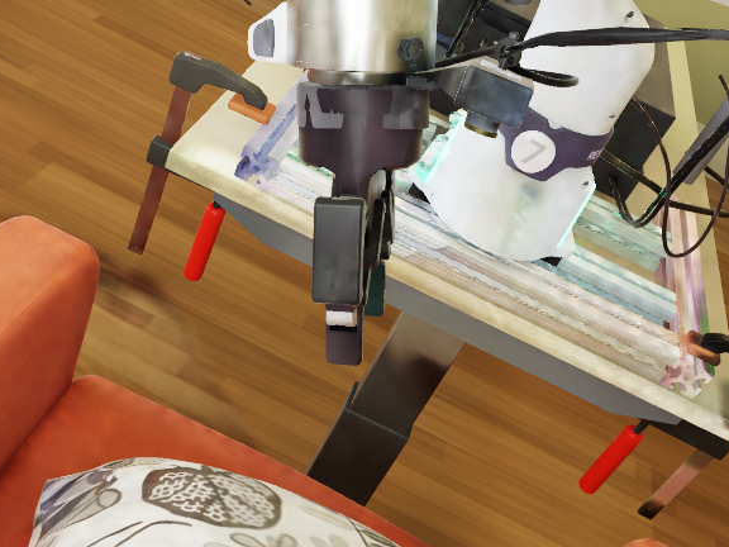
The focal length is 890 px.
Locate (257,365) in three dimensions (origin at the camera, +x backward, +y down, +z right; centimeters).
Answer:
(-176.0, 18.1, -21.1)

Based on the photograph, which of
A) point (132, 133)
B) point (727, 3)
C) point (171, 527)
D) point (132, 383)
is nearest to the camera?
point (171, 527)

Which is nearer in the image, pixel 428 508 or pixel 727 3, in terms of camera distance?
pixel 727 3

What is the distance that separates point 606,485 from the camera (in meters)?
1.906

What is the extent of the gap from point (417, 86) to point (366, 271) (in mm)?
108

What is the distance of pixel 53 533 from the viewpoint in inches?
26.12

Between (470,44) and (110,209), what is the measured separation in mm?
1099

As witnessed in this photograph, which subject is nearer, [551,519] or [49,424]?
[49,424]

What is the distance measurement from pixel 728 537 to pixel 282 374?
1.029 m

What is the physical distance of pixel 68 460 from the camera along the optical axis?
0.863 m

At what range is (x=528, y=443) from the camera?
190.6cm

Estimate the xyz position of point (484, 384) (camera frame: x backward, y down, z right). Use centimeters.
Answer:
(-199.8, 24.7, 26.7)

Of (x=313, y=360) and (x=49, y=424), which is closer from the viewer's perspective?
(x=49, y=424)

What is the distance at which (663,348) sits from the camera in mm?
863

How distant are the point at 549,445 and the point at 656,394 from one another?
3.544 ft

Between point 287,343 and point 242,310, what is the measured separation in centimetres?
11.9

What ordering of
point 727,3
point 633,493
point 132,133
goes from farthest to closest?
point 132,133, point 633,493, point 727,3

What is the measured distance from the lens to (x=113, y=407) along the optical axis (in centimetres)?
93.3

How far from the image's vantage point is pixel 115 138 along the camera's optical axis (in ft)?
7.036

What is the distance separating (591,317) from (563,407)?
1242 millimetres

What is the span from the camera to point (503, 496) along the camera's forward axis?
5.764 ft

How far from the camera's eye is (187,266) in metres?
1.015

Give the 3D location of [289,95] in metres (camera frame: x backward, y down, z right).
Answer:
(-0.950, -0.189, -0.080)
